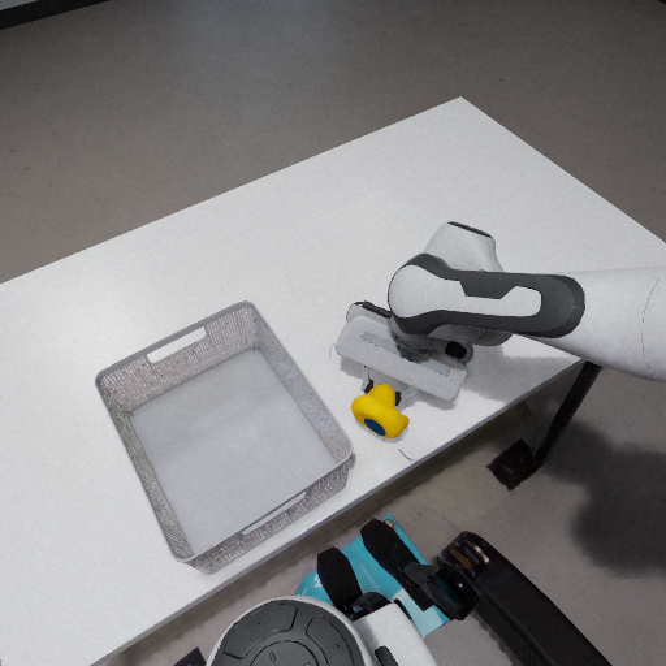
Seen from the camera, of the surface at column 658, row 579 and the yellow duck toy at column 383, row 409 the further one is the surface at column 658, row 579.
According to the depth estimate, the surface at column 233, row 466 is 36 inches from the camera.
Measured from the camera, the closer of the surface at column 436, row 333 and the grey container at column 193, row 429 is the surface at column 436, row 333.
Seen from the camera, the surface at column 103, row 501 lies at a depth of 35 inches.
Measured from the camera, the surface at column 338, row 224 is 49 inches away.
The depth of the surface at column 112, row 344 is 43 inches.
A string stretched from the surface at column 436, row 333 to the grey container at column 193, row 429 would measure 19 inches.
